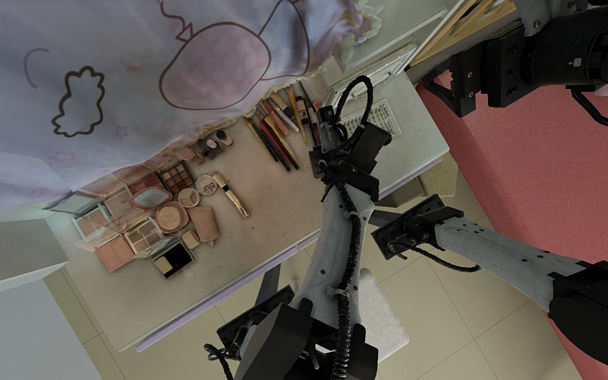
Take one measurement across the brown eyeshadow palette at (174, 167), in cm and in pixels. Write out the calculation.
Physical size ≈ 6.8 cm
Endpoints: (162, 179), (182, 160)
Size in the image = √((182 − 162)² + (179 − 160)²) = 28 px
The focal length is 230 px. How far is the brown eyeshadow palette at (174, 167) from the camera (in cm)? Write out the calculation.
Distance from the camera = focal length × physical size ÷ size in the image = 230 × 6.8 ÷ 28 = 55.9 cm
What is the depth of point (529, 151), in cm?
95.9
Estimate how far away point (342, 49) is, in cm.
39.2
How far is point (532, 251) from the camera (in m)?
0.306
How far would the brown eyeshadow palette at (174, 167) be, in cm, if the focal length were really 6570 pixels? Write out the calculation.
Distance from the camera = focal length × physical size ÷ size in the image = 6570 × 6.8 ÷ 28 = 1595.6 cm
